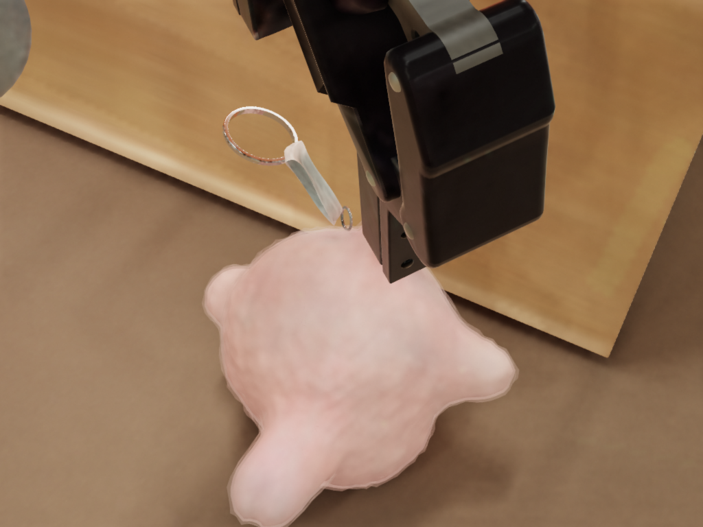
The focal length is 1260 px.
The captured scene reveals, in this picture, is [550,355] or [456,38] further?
[550,355]

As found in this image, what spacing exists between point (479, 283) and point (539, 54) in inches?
11.07

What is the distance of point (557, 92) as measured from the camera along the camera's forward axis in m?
0.430

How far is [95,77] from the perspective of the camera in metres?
0.516

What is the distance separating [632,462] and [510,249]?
0.297 feet

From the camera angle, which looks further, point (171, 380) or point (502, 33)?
point (171, 380)

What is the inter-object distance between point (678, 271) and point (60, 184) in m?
0.265

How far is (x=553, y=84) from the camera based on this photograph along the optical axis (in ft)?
1.407

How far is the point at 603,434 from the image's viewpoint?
1.543 ft

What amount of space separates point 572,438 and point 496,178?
0.248 meters

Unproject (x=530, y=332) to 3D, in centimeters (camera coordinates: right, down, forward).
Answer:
(7.1, 2.7, 50.4)

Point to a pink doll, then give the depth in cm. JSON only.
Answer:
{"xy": [334, 396], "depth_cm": 39.3}

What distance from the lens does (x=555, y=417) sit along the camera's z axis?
47.3 cm

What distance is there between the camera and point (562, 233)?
1.525 feet

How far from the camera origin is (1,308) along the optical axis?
472 millimetres

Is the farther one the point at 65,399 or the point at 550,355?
the point at 550,355

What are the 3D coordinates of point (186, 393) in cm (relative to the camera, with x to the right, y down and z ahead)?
(-5.9, 4.7, 45.5)

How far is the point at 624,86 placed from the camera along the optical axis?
418 mm
